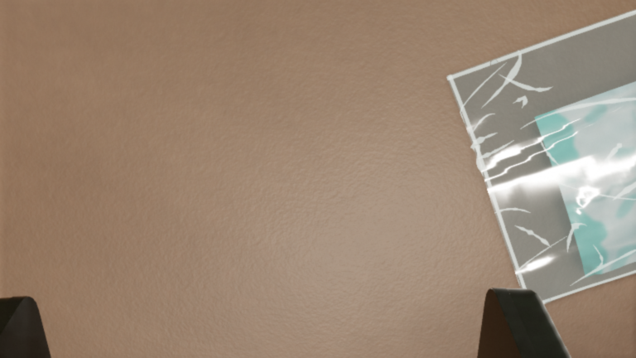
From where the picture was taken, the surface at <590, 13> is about 21.2 cm away.
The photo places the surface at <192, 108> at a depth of 22.4 cm.
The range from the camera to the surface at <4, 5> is 21.3 cm.
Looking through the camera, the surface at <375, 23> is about 21.4 cm away.
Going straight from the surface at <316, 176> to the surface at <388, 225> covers 3.1 cm.
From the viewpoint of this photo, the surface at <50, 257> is 24.3 cm away.
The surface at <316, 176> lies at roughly 23.2 cm from the camera.
